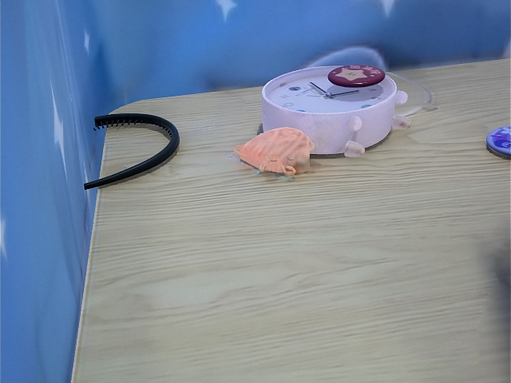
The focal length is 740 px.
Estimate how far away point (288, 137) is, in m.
0.607
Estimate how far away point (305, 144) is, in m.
0.603
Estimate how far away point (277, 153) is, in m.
0.610
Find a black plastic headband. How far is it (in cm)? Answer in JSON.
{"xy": [118, 175], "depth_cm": 61.9}
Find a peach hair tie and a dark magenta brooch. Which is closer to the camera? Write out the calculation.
Peach hair tie: pixel (287, 153), depth ~ 60.7 cm
Dark magenta brooch: pixel (354, 73), depth ~ 67.3 cm
Compare the depths: 60.7 < 67.3
Closer to the camera: peach hair tie
